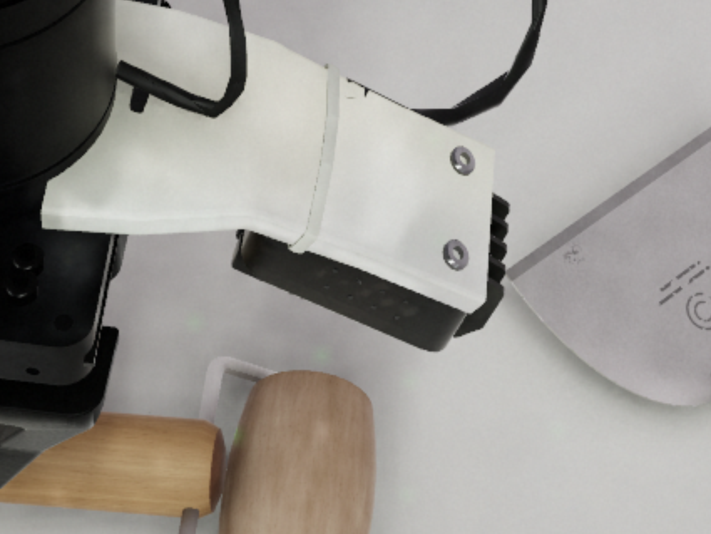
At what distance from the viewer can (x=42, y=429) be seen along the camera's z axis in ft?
1.139

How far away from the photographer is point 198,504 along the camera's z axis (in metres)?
0.429

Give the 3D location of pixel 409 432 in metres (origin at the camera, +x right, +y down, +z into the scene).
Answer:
(0.014, 0.044, 0.482)

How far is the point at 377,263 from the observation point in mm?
338

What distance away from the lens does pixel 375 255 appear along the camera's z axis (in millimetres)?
336

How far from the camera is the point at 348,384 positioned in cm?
45.1

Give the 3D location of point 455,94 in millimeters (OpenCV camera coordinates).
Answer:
(31, -53, 556)

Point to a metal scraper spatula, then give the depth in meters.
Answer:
[648, 318], 0.496 meters

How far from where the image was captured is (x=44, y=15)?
0.289 metres

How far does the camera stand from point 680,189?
513 mm

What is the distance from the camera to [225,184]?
12.89 inches
